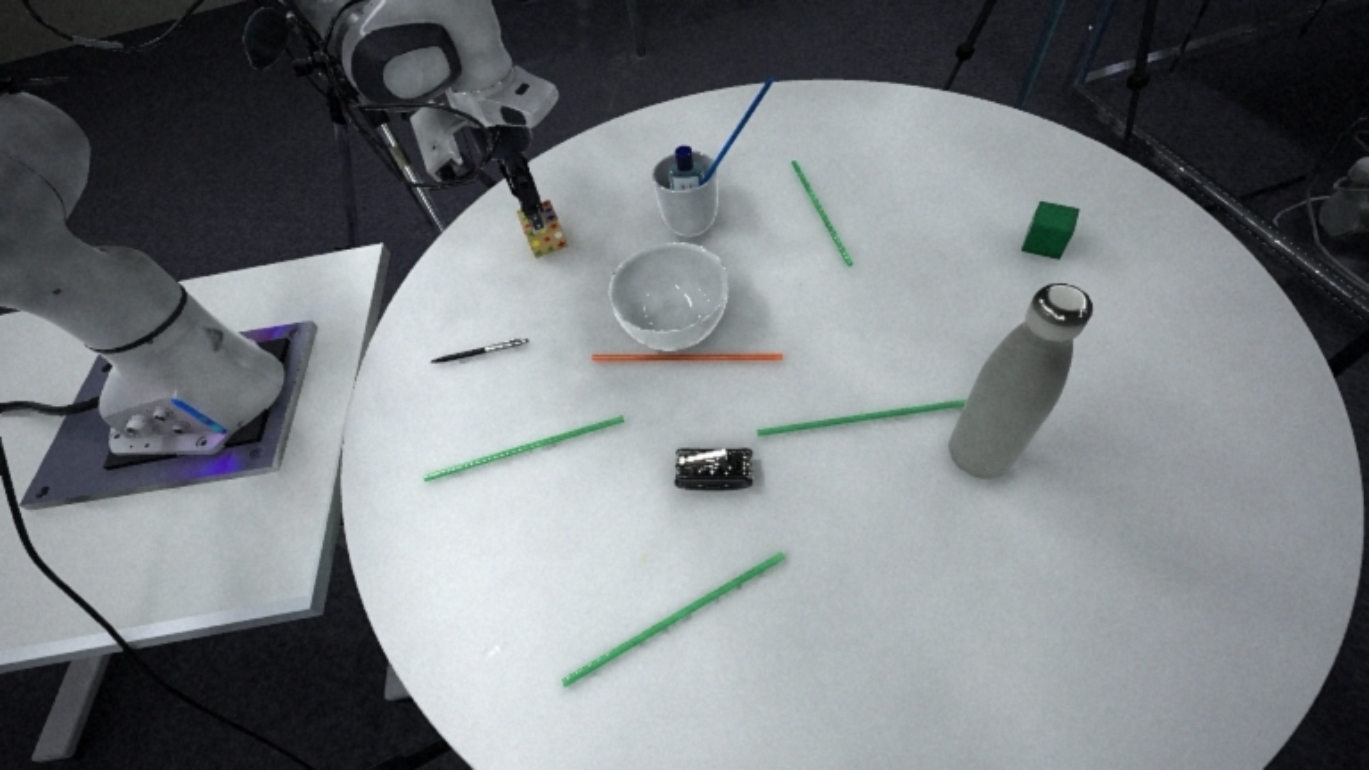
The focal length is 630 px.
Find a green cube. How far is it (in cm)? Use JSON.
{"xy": [1050, 225], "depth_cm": 81.1}
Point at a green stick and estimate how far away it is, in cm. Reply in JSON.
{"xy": [726, 589], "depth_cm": 63.4}
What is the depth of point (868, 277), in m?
0.863
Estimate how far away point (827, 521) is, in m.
0.671
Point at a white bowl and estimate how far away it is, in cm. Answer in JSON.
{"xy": [681, 287], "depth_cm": 86.3}
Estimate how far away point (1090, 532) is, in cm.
63.3
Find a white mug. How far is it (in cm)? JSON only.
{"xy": [694, 216], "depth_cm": 90.0}
